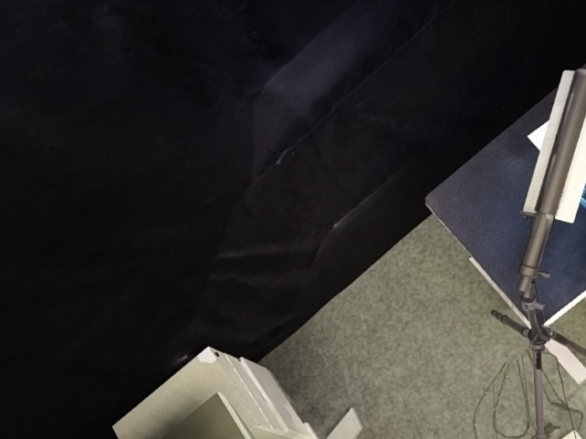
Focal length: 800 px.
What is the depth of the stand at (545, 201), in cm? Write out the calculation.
Actual size ≈ 13.0 cm
Edges: (526, 196), (576, 211)
Apparent size = √((576 − 526)² + (211 − 196)²) = 52 px
Depth = focal length × actual size / apparent size = 800 × 13.0 / 52 = 200.0 cm
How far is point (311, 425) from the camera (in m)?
3.550
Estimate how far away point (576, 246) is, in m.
2.506
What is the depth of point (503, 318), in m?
2.922
